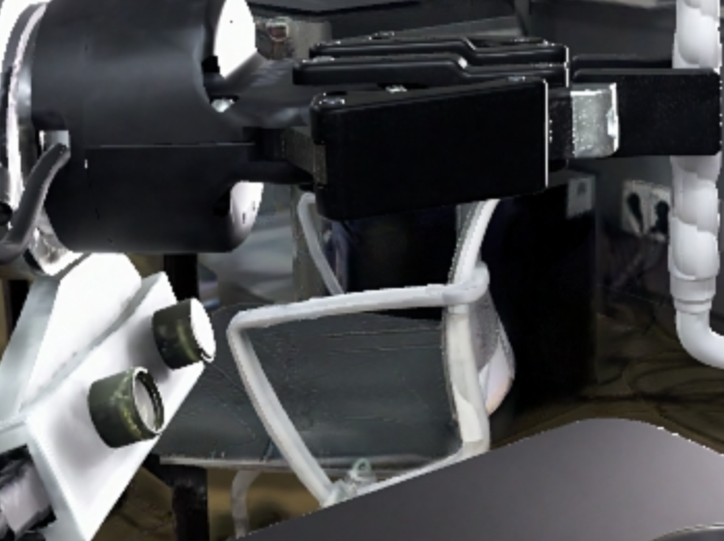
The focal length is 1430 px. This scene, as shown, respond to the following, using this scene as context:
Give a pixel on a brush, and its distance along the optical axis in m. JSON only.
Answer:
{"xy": [695, 287], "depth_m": 0.385}

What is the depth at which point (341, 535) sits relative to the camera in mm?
927

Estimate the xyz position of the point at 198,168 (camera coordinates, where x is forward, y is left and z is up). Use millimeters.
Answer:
(361, 41, 26)

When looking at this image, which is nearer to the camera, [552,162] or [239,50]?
[552,162]

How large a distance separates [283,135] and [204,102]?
22 mm

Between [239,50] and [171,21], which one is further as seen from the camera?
[239,50]

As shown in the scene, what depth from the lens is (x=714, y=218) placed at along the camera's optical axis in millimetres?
377

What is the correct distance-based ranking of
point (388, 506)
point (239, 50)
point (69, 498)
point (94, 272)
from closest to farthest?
point (69, 498) → point (239, 50) → point (94, 272) → point (388, 506)

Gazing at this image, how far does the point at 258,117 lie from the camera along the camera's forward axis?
1.154 ft

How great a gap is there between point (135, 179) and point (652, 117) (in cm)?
13.2

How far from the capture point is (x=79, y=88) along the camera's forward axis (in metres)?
0.361

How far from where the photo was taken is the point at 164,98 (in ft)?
1.175

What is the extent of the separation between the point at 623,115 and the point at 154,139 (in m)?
0.119

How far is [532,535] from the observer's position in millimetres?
925

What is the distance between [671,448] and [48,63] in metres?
0.770

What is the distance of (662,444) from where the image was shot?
105.4 cm

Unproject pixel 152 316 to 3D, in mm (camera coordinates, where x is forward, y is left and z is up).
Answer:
(446, 65, -14)

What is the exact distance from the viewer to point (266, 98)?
35.6 centimetres
